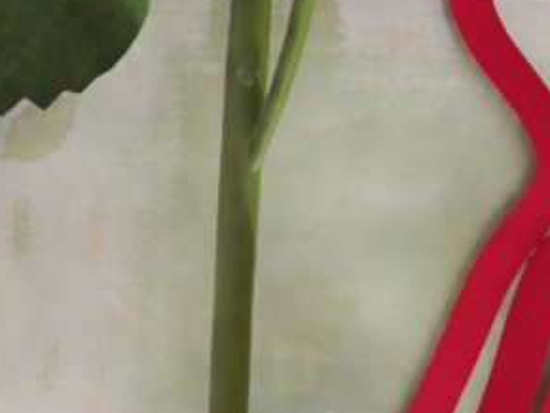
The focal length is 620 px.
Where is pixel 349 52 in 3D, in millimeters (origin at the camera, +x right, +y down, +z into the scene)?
(20, -42, 171)

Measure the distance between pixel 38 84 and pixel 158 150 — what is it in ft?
0.411

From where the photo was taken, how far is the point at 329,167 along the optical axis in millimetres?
171

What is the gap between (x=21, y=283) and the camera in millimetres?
170

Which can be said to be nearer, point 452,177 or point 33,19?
point 33,19

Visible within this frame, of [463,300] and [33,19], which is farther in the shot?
[463,300]

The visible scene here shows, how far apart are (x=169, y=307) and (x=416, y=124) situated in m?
0.084

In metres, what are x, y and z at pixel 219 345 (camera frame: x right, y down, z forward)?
(-0.006, 0.015, 0.068)

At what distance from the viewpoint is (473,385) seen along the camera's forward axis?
171mm

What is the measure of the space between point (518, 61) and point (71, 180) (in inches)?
4.91

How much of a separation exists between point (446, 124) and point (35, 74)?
0.141 meters

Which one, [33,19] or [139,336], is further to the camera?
[139,336]

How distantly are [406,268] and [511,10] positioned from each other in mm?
74

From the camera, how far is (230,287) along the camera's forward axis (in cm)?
6.7

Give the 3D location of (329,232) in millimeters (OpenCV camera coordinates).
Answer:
(15, 7, 171)

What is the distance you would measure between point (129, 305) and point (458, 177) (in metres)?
0.096

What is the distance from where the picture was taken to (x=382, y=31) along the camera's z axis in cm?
17.1

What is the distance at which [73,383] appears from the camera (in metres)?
0.171

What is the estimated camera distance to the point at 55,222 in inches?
6.71

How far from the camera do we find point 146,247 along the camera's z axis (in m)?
0.171

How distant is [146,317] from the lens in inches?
6.72
